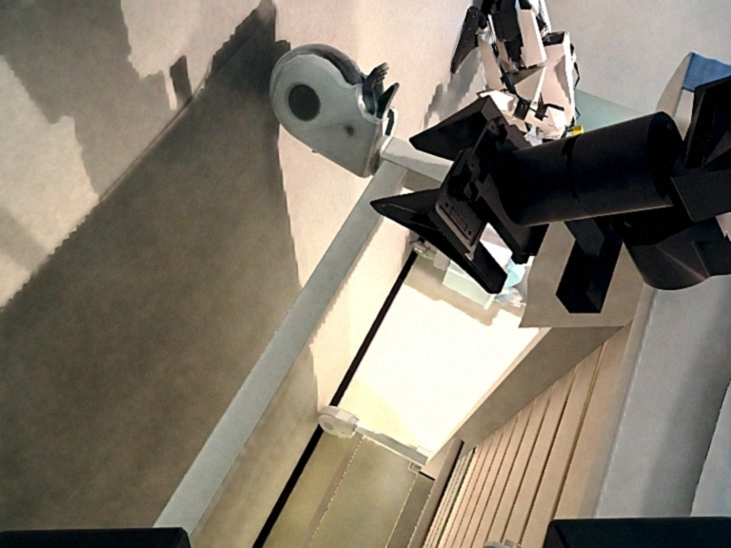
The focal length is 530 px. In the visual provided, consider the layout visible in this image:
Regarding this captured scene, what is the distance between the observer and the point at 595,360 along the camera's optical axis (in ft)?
2.424

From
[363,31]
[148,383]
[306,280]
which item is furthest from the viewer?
[306,280]

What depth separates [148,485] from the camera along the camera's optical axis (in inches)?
33.22

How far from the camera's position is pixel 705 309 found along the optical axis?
40.8 cm

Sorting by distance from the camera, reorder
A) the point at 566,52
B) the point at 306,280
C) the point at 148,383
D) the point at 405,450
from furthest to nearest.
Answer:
the point at 405,450
the point at 566,52
the point at 306,280
the point at 148,383

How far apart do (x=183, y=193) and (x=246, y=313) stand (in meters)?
0.369

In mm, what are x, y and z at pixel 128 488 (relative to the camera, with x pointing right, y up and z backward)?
(-346, -313, -776)

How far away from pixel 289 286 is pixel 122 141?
24.83 inches

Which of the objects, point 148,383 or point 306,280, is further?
point 306,280

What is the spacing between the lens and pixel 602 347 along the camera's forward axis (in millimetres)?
734

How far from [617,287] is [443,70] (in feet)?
3.693

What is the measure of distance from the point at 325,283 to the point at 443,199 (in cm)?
21.6

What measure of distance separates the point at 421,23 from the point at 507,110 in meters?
0.448

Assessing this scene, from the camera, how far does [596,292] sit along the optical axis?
40.1 cm

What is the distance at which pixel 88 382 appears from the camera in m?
0.571

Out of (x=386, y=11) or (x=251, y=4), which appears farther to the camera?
(x=386, y=11)

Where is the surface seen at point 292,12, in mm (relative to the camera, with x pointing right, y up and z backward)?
(-87, 311, -633)

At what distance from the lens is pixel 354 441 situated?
6.638 feet

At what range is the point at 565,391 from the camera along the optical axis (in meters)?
0.814

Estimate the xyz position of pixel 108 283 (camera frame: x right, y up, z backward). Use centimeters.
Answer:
(-25.6, -1.0, -53.1)

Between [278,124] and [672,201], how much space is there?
0.528m

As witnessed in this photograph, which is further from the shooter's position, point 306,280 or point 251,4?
point 306,280

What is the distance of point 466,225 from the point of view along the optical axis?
385mm
